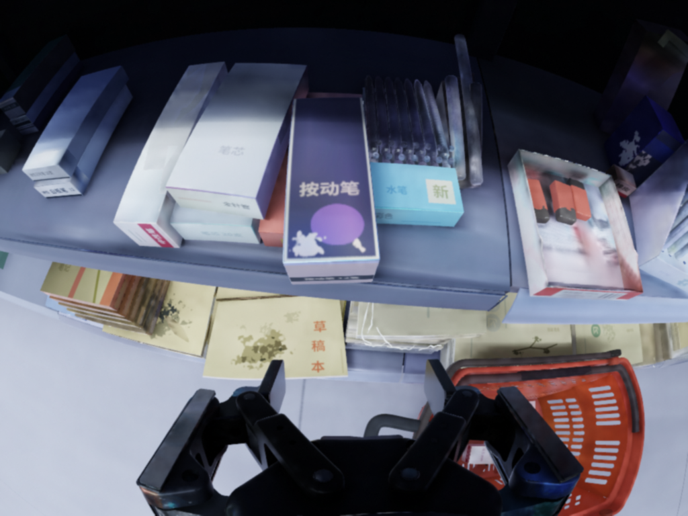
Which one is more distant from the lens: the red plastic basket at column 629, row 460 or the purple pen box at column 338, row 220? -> the red plastic basket
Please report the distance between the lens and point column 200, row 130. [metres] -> 0.209 m
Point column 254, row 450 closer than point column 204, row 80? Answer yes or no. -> yes
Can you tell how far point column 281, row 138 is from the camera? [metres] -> 0.216 m
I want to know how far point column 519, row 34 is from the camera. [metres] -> 0.322 m
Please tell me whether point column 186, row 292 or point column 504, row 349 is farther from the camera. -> point column 186, row 292
